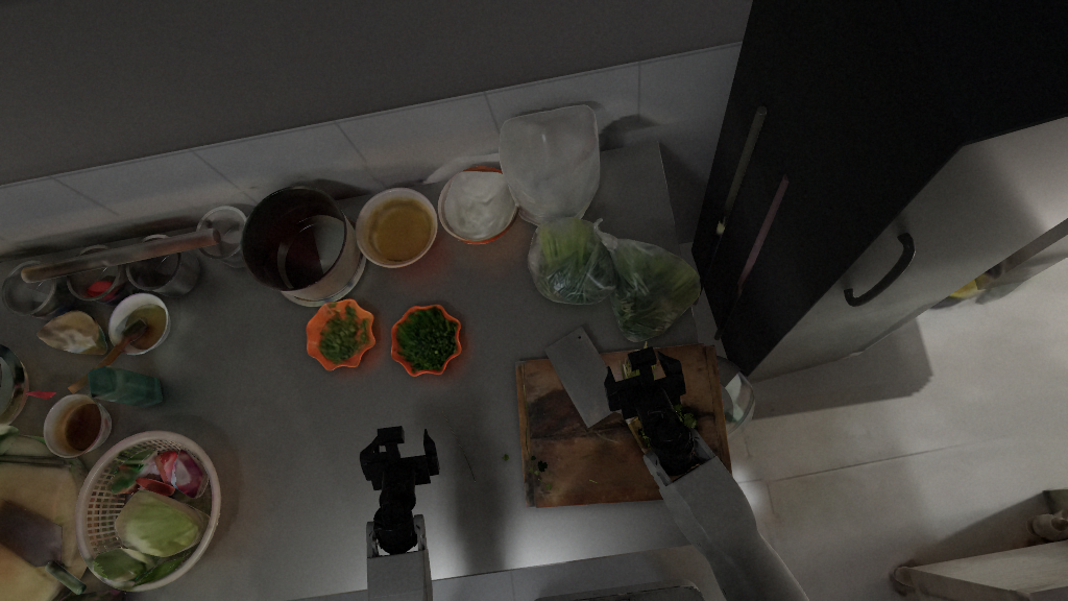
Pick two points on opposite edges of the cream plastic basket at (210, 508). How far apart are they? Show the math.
Actual size ≈ 32.2 cm
Edge pixels: (89, 569), (205, 452)
Size in pixels = √((205 - 89)² + (569 - 452)²) = 165 px
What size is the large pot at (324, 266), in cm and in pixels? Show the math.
Actual size ≈ 27.3 cm
Edge pixels: (258, 203), (348, 293)
Size in pixels = √((348 - 258)² + (293 - 203)²) = 127 px
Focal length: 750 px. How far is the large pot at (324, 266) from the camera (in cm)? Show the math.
Depth = focal length × actual size / size in pixels = 750 × 27.3 / 127 = 161.2 cm
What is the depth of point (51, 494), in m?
1.62
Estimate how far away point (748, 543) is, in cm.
109.4
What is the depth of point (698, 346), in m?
1.57
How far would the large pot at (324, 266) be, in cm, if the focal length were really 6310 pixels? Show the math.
Depth = focal length × actual size / size in pixels = 6310 × 27.3 / 127 = 1356.4 cm
